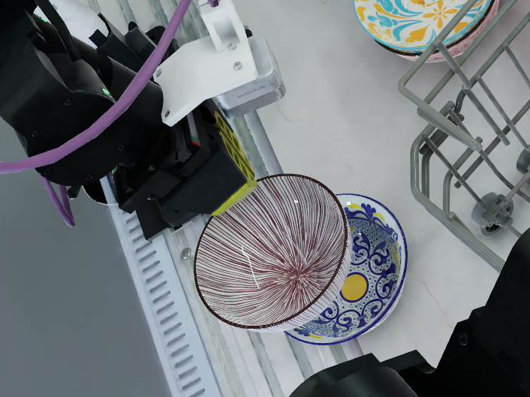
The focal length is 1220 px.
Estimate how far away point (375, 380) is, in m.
0.419
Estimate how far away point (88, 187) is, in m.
1.200
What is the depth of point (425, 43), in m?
1.014
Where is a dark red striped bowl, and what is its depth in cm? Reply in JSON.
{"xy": [291, 235], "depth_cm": 87.5}
